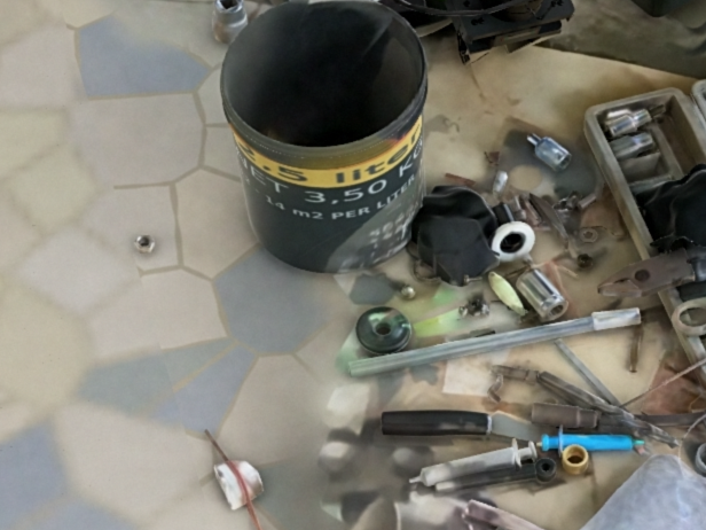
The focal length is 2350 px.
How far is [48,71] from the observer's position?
7.041ft

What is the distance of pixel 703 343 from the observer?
190.9cm

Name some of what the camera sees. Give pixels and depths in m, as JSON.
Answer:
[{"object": "dark bucket", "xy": [355, 150], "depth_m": 1.853}, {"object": "brown pliers", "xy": [689, 265], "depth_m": 1.926}, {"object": "black cloth", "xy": [465, 225], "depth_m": 1.964}]

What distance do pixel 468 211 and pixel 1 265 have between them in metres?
0.402

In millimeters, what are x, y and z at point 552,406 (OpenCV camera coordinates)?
(159, 113, 1874)

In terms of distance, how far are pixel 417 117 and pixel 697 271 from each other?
0.261 metres

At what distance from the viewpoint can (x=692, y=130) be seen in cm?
203.0

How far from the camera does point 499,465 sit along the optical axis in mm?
1850

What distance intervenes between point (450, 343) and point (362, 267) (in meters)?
0.111

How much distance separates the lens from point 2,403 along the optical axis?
6.288ft

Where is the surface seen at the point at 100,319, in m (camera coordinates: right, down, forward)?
(-0.212, 0.046, 1.966)

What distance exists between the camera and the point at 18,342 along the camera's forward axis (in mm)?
1954

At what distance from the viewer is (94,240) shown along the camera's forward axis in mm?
2020

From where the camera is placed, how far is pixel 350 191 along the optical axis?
1.895 metres
